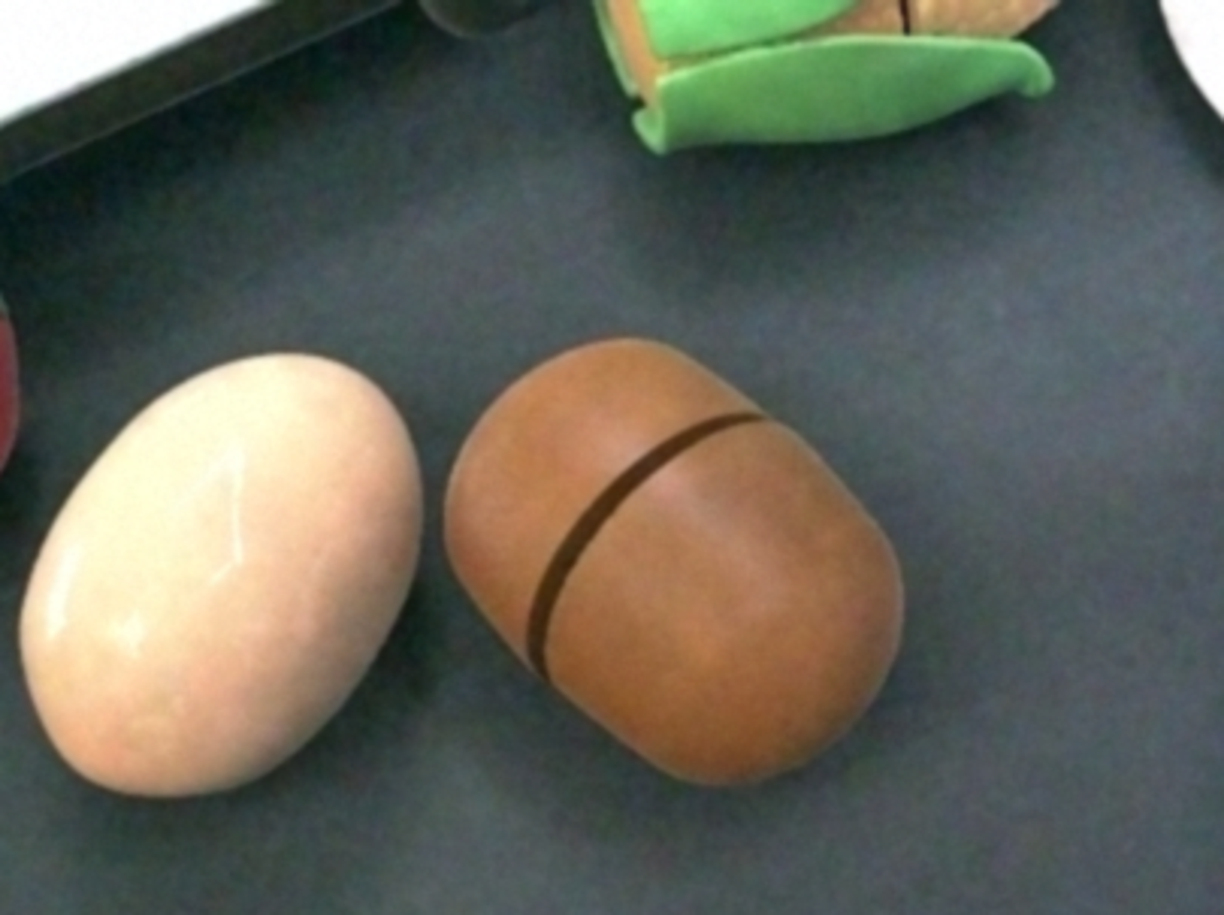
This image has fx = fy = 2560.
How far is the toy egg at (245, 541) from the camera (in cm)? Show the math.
Physical span ≈ 6.0 cm
Endpoints: (87, 778), (359, 371)
Span in pixels = √((359 − 87)² + (778 − 371)²) = 490 px
Distance = focal length × physical span ÷ span in pixels = 2560 × 6.0 ÷ 490 = 31.3 cm
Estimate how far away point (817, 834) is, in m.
0.330
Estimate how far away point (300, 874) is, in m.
0.330
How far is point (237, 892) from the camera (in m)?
0.329
